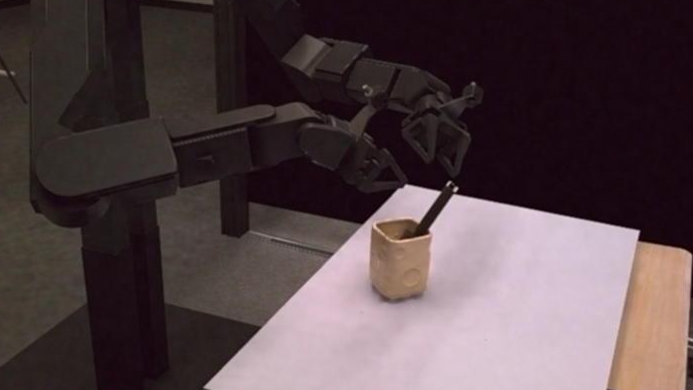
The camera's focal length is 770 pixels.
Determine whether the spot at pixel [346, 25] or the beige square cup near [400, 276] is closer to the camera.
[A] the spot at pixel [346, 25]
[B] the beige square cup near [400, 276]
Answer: B
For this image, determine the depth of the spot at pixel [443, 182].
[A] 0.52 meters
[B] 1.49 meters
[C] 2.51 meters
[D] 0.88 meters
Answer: C
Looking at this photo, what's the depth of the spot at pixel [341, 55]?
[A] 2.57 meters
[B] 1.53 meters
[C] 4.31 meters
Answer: B
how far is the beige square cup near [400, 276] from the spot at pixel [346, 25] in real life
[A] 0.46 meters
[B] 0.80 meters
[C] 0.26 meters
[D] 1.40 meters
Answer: D
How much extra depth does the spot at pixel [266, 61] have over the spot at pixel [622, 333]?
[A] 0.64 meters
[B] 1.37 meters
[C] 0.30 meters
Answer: B
